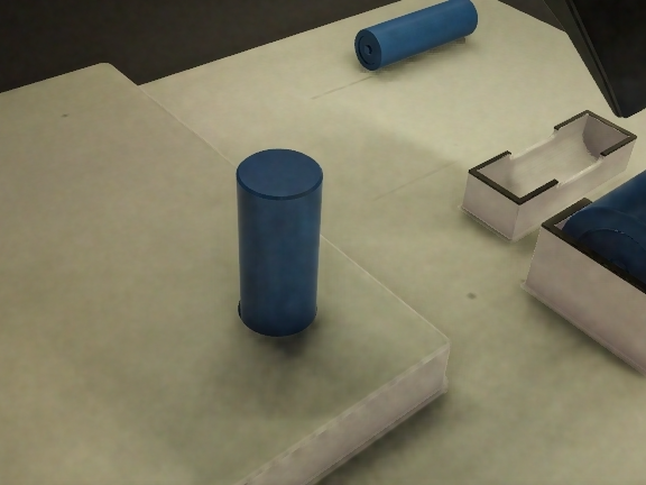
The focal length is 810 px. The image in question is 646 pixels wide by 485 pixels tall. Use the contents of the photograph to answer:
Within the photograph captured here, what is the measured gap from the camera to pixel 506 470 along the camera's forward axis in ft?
0.532

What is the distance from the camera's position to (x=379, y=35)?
0.276 metres

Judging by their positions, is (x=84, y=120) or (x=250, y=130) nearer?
(x=84, y=120)

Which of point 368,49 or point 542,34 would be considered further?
point 542,34

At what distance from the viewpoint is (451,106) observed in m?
0.269

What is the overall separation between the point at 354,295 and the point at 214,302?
31mm

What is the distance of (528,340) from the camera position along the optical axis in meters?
0.189

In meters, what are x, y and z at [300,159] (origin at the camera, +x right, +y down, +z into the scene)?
(-0.004, -0.016, 0.155)

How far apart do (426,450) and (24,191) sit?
0.116m

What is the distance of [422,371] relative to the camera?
0.543 ft

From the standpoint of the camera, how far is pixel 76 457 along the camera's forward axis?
145mm

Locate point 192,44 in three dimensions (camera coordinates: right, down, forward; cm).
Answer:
(-5.0, -7.5, 30.9)

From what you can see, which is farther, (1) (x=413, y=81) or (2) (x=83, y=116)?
(1) (x=413, y=81)

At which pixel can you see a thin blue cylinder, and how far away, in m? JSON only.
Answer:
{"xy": [388, 43], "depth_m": 0.277}

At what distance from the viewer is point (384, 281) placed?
0.203m

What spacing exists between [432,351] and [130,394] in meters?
0.061

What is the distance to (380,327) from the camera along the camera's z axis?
172mm

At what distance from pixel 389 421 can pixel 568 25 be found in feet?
0.291
